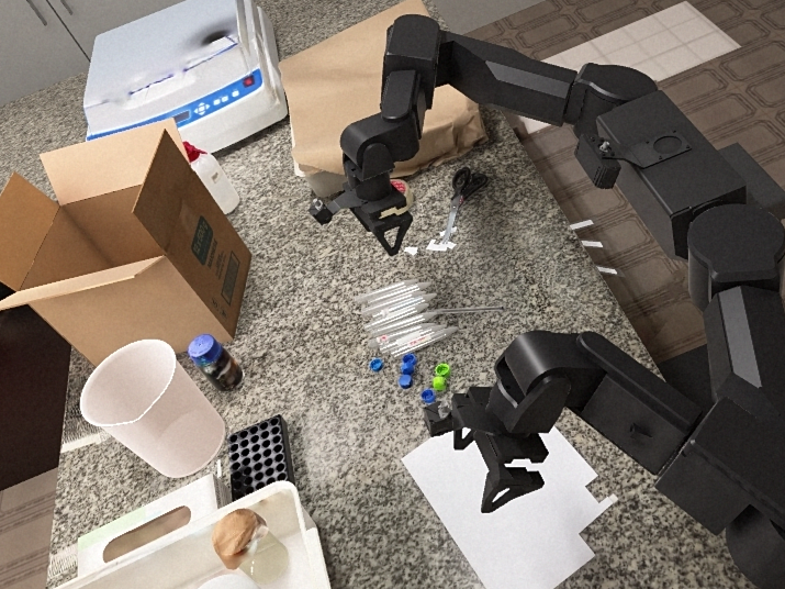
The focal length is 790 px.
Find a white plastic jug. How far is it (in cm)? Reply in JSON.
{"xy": [168, 412], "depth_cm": 117.5}
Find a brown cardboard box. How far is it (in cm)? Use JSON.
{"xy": [98, 281], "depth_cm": 122.5}
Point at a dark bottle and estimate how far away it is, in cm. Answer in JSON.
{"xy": [227, 371], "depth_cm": 134.6}
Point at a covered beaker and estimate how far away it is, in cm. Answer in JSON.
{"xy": [273, 559], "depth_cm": 107.8}
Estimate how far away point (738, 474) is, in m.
0.746
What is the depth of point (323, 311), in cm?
144.5
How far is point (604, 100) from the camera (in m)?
1.262
